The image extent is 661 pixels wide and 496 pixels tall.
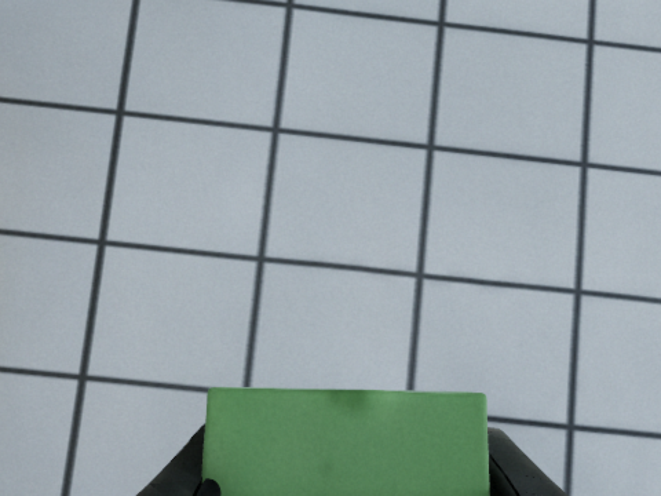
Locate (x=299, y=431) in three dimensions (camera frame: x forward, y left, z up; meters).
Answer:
(0.095, 0.004, -0.022)

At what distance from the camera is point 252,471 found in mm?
94

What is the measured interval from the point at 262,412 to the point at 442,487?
0.023 meters

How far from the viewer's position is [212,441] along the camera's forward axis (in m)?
0.094

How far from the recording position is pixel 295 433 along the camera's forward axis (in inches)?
3.72

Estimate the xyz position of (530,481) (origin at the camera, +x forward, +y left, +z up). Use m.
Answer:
(0.095, -0.024, -0.028)

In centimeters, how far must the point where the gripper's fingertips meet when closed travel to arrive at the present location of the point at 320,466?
2.5

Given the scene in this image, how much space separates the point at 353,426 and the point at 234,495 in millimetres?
16

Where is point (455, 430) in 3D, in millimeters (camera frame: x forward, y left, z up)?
(95, -15, -22)

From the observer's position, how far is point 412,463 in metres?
0.094

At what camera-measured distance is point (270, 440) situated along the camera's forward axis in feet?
0.310

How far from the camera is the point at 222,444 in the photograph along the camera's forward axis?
0.094 m

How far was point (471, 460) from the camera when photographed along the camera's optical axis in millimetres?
94

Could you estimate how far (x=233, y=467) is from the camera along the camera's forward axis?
0.094 meters

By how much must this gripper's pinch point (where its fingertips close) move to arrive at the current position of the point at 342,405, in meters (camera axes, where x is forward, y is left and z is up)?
(-0.022, 0.000, 0.015)

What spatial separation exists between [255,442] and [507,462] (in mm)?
32

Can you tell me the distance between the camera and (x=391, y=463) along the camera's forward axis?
94 millimetres

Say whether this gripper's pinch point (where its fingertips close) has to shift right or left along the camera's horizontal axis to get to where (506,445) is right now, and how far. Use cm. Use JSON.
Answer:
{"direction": "right", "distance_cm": 2.2}
